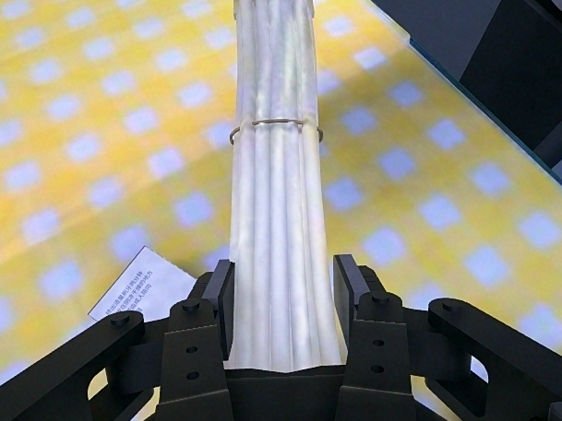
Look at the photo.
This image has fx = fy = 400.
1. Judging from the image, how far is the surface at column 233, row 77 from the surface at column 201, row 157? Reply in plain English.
My estimate is 93 mm.
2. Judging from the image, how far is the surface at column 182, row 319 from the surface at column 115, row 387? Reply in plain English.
My estimate is 25 mm.
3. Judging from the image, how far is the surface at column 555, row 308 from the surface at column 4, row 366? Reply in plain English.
My estimate is 381 mm.
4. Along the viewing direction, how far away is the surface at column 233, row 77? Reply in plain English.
That's 375 mm.
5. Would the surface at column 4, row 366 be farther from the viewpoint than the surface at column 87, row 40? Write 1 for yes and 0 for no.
0
